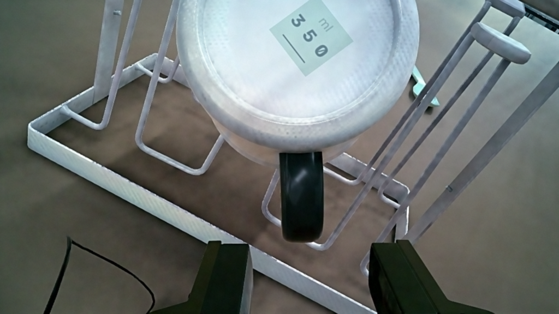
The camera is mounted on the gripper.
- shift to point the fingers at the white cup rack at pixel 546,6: 10.3 centimeters to the right / 10.0 centimeters up
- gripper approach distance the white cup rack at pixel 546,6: 3.6 centimeters
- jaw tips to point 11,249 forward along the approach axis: 1.7 centimeters
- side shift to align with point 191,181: 6.7 centimeters to the left
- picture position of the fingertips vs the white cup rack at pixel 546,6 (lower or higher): lower
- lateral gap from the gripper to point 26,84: 17.5 centimeters to the left
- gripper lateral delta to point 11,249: 13.2 centimeters to the left
